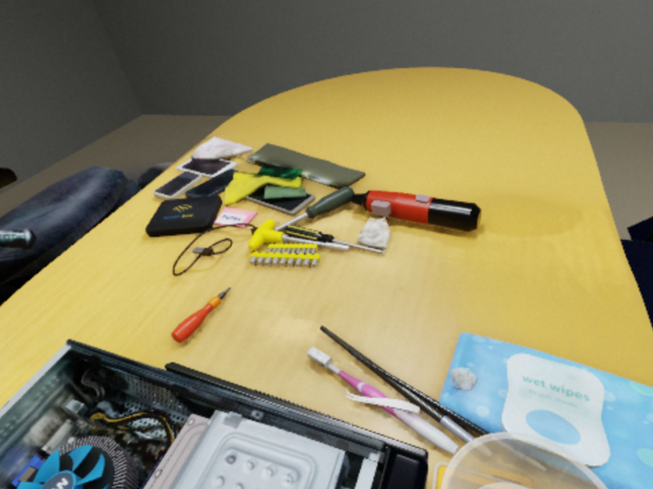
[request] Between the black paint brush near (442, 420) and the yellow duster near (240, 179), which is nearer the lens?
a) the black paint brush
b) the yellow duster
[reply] a)
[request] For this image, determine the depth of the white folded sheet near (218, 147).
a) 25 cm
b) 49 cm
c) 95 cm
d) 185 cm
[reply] c)
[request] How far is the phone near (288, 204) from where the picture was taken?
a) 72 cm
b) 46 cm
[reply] a)
